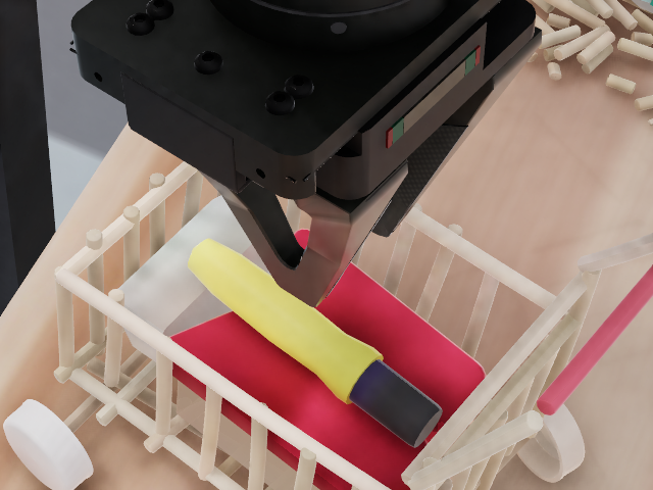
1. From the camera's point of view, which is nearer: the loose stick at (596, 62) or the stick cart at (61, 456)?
the stick cart
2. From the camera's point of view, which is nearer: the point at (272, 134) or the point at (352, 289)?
the point at (272, 134)
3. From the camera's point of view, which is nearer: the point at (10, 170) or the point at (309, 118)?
the point at (309, 118)
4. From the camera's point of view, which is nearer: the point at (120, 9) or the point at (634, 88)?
the point at (120, 9)
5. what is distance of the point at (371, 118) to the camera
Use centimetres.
33.2 cm
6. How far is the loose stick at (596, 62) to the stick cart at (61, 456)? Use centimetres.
26.7 cm
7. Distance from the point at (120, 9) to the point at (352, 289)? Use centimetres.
16.4 cm
